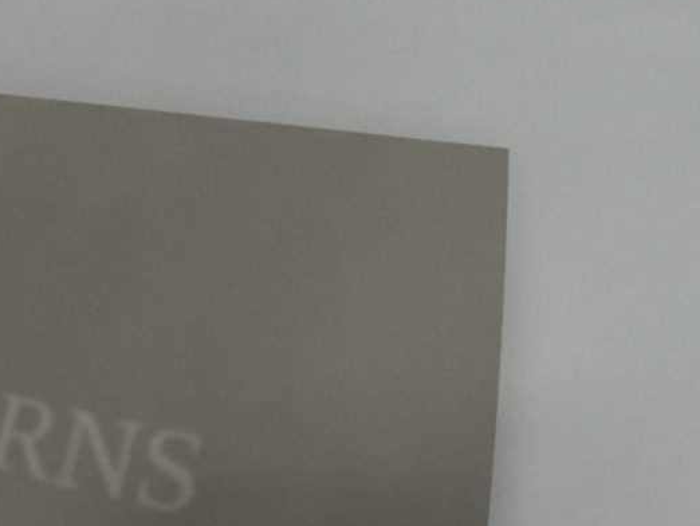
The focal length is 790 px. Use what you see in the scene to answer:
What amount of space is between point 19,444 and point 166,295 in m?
0.04

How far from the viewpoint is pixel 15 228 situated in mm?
137

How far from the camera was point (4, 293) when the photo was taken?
131mm

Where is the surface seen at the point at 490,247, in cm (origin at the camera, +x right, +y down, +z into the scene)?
(2.4, -0.2, 13.5)

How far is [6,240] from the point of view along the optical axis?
0.445 feet

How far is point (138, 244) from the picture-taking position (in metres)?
0.14

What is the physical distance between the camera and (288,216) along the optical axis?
0.14 m

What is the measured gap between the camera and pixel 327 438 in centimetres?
12.1

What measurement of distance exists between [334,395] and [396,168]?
44 mm

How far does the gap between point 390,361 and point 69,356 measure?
2.10 inches

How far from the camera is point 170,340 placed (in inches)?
5.03

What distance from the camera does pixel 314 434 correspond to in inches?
4.76

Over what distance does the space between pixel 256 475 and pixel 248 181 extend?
0.174ft

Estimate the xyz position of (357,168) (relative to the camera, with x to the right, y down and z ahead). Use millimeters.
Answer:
(1, -17, 143)

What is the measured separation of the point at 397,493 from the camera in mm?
117

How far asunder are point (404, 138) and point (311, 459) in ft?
0.20

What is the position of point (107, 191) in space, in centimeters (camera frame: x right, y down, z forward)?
(-4.5, -1.3, 14.0)

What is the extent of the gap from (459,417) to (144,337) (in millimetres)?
53
